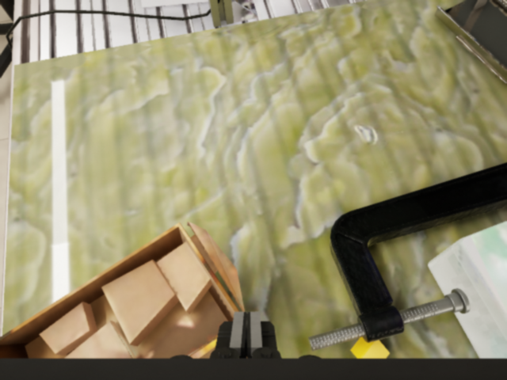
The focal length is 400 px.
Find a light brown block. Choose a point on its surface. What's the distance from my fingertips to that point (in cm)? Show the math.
Where the fingertips would meet: pixel (247, 334), depth ≈ 20.8 cm
Light brown block: pixel (143, 287), depth ≈ 30.7 cm
Forward = object depth - fingertip depth = 30.7 - 20.8 = 9.9 cm
Right of the fingertips ≈ -8.0 cm
Down from the fingertips ≈ 0.0 cm
Distance = √(forward² + right² + down²) = √(9.9² + (-8.0)² + 0.0²) = 12.7 cm
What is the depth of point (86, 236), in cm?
45.8
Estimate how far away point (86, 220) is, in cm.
46.6
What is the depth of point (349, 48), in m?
0.555
